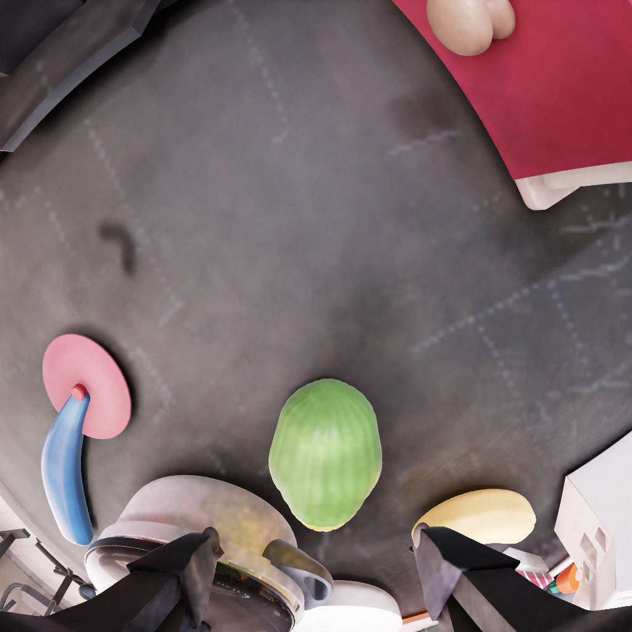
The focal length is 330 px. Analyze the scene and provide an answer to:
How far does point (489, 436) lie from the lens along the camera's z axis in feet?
0.512

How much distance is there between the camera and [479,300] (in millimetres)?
137

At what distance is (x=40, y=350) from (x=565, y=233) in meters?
0.292

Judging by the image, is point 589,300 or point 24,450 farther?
point 24,450

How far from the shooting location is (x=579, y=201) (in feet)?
0.406

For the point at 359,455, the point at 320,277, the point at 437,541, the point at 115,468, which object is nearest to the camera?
the point at 437,541

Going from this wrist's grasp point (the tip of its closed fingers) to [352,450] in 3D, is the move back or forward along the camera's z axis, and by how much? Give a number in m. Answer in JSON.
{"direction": "forward", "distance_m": 0.022}

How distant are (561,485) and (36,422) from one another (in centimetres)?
37.4

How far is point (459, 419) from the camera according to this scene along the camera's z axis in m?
0.152

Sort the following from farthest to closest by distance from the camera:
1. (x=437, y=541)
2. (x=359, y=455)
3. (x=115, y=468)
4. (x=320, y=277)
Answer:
(x=115, y=468) > (x=320, y=277) > (x=359, y=455) > (x=437, y=541)

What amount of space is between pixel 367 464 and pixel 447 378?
0.062m

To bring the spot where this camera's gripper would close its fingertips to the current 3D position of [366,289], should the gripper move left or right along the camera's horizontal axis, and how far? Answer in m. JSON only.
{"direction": "right", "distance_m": 0.021}

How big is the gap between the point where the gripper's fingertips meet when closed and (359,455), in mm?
35

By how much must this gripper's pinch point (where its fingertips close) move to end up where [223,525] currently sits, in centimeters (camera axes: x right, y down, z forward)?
(-4.3, 2.5, 4.1)

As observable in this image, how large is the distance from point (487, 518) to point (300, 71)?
0.778 ft

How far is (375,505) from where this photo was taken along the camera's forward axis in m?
0.167

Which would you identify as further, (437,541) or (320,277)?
(320,277)

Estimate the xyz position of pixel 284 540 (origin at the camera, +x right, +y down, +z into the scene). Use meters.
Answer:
(-0.016, 0.114, 0.139)

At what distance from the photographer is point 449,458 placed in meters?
0.159

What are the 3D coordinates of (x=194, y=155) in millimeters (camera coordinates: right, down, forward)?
(-51, -68, 120)

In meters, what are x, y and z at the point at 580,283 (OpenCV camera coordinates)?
(0.141, -0.017, 0.135)

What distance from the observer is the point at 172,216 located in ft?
0.416

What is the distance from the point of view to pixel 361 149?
0.396 ft

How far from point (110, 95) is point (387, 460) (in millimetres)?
231

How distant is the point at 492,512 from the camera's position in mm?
138

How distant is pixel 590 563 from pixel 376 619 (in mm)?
180

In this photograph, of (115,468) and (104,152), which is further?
(115,468)
